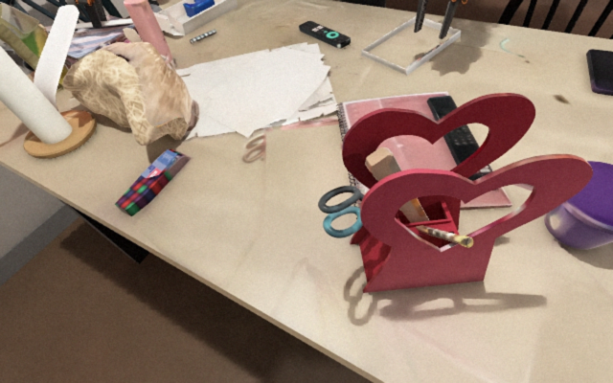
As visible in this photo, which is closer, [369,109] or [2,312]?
[369,109]

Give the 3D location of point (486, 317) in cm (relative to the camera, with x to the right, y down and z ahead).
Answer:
(22.1, 15.5, 38.4)

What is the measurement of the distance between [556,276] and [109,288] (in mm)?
1456

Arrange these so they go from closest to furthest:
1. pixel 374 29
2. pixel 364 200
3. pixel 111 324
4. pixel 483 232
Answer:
pixel 364 200
pixel 483 232
pixel 374 29
pixel 111 324

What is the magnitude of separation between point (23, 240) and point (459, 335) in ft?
5.57

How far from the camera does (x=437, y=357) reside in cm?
36.3

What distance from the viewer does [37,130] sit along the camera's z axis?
1.993 ft

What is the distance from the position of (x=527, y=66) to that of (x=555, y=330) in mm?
576

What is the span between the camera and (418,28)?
63.1 cm

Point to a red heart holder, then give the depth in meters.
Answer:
(415,257), 0.336 meters

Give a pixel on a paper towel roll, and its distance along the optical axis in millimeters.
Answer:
[43, 123], 602 millimeters

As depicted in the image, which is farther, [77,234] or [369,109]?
[77,234]

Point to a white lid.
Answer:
(453, 32)

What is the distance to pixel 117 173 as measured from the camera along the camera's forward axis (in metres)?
0.59

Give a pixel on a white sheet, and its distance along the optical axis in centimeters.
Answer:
(313, 112), 64.0 centimeters

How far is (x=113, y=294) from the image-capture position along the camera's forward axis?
1260 mm

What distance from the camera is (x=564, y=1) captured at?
1552 mm

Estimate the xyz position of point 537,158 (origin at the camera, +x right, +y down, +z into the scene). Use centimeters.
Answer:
(16.6, -2.4, 22.4)

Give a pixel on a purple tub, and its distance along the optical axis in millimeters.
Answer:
(557, 227), 421 millimeters

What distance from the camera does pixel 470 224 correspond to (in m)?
0.46

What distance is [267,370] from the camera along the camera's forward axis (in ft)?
3.45

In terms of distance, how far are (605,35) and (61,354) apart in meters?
2.71
